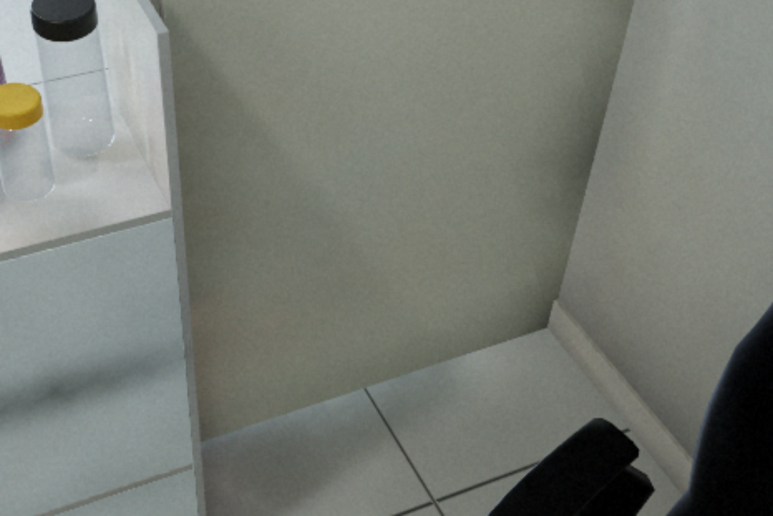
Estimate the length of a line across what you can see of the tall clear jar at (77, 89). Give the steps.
True size: about 8.2 cm
Edges: (45, 95), (107, 85)
Apparent size = sqrt((107 - 45)^2 + (95 - 85)^2) = 63 px
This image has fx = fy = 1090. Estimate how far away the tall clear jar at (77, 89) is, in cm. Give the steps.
Depth = focal length * true size / apparent size = 1090 * 8.2 / 63 = 141.9 cm
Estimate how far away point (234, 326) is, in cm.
203.3
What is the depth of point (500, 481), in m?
2.164
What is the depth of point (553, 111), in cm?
201.3
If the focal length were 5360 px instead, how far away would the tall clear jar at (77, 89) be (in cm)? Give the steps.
Depth = focal length * true size / apparent size = 5360 * 8.2 / 63 = 697.7 cm
